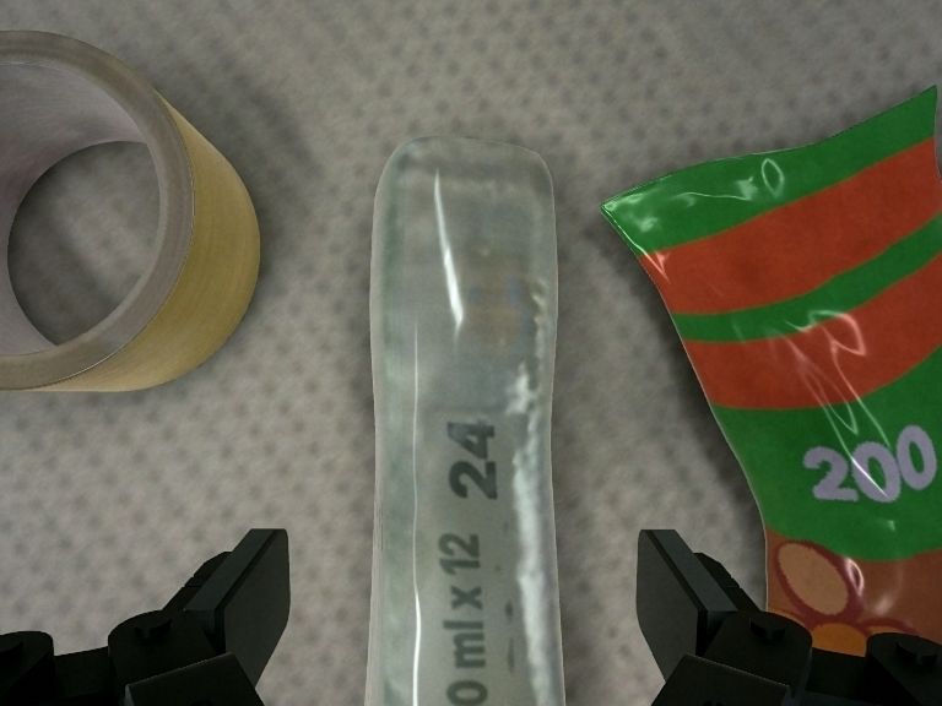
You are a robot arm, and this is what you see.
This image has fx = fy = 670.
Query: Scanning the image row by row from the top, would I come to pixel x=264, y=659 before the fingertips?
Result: No.
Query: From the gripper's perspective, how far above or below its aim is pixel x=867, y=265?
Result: It's 6.6 centimeters up.
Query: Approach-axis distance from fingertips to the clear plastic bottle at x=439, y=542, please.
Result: Around 0.9 centimeters to go.
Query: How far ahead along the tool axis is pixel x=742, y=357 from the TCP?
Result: 4.6 centimeters from the fingertips.
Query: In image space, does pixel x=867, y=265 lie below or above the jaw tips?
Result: In the picture, pixel x=867, y=265 is above the jaw tips.
